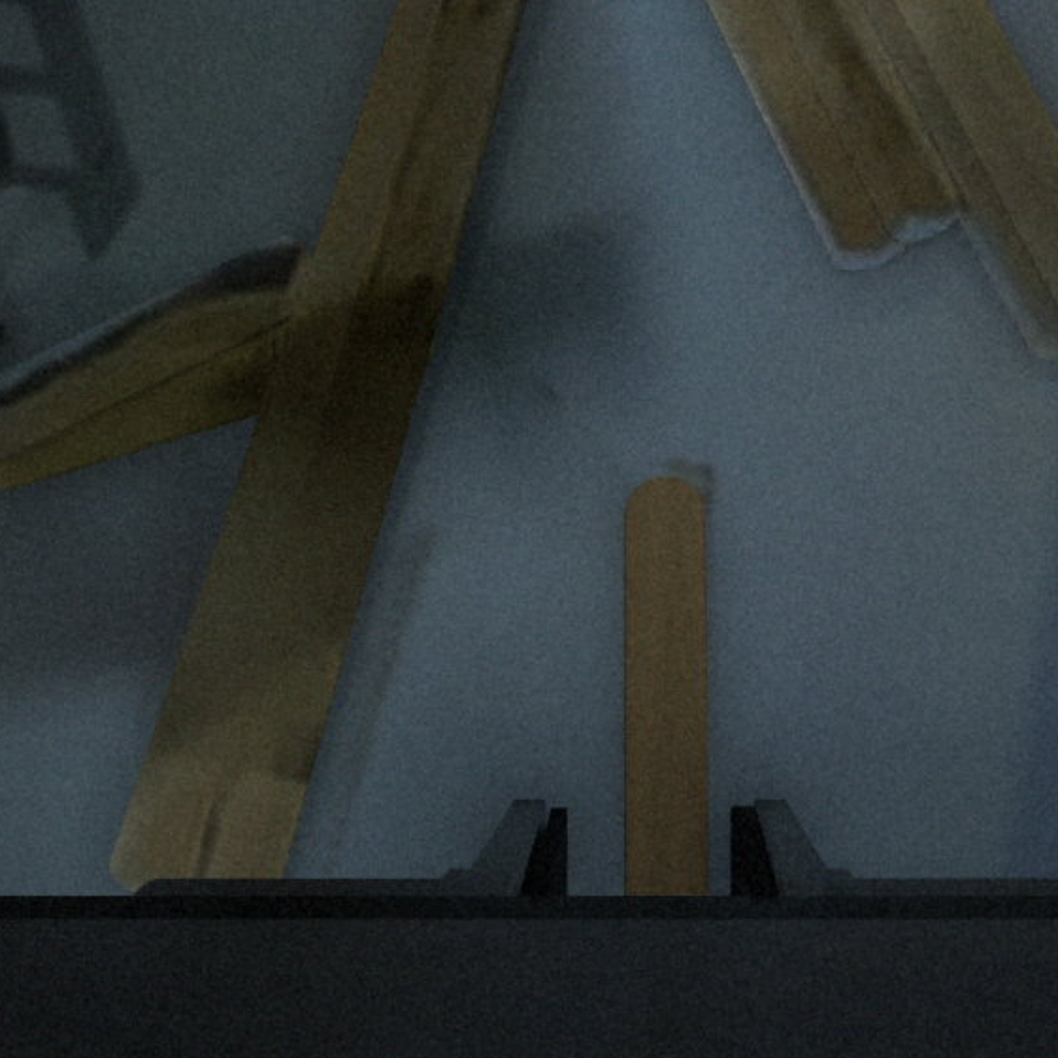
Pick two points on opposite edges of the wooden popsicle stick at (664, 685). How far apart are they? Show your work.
Physical size ~ 1.1 cm
Edges: (624, 685), (707, 685)
Size in the image = 707 - 624 = 83 px
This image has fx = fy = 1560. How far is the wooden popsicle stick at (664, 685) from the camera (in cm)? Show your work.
Distance from the camera = focal length * physical size / size in the image = 1560 * 1.1 / 83 = 20.7 cm
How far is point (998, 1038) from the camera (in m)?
0.082
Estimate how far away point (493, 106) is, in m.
0.209
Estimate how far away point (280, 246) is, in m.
0.210
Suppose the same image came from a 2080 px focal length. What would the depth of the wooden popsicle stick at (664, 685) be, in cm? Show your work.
Distance from the camera = focal length * physical size / size in the image = 2080 * 1.1 / 83 = 27.6 cm
